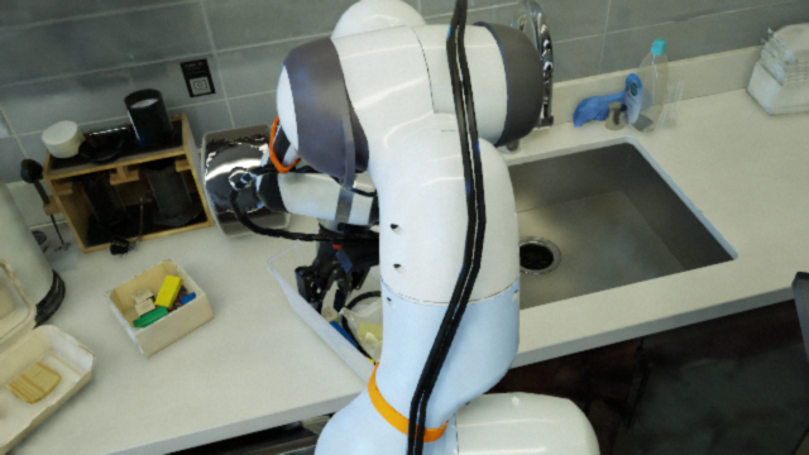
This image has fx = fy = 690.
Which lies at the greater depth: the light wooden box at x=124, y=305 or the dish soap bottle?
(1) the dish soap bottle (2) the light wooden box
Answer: 1
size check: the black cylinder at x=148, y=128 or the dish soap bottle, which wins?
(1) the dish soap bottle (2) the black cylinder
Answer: 1
